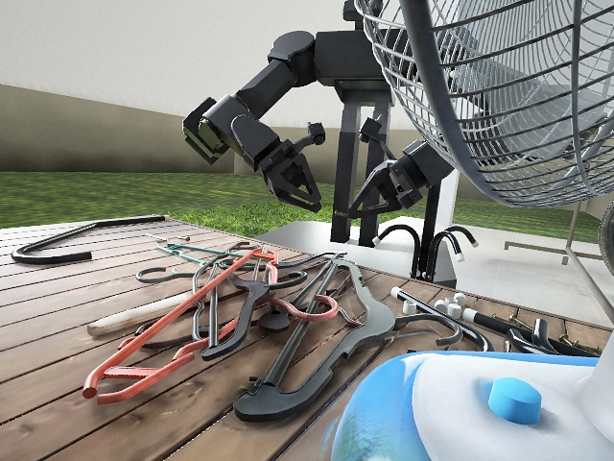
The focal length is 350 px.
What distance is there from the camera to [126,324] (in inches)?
13.14

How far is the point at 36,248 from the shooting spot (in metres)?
0.549

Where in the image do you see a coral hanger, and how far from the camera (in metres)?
[145, 373], 0.249 metres

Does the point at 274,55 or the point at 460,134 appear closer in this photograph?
the point at 460,134

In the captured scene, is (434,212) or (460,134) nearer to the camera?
(460,134)

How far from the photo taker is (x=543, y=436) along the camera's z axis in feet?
0.500

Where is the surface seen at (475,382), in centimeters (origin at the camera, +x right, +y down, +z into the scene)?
(9.2, 8.4, 19.1)

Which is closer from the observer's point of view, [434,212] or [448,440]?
[448,440]

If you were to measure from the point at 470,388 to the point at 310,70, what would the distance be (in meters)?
0.964

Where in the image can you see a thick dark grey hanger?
(382, 315)

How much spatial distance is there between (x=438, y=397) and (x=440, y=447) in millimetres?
34

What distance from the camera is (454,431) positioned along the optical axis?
0.155 meters

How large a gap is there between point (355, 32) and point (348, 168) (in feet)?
1.214

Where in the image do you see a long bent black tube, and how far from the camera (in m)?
[18,256], 0.485 m

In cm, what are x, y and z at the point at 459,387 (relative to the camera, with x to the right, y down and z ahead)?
(8.2, 8.4, 18.7)

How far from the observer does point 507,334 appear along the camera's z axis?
1.187ft

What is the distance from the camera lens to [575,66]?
10.2 centimetres

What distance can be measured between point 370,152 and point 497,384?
0.946m

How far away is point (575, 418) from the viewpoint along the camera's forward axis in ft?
0.537

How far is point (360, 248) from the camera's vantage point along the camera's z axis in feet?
3.567

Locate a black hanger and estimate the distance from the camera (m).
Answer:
(256, 286), 0.390 m
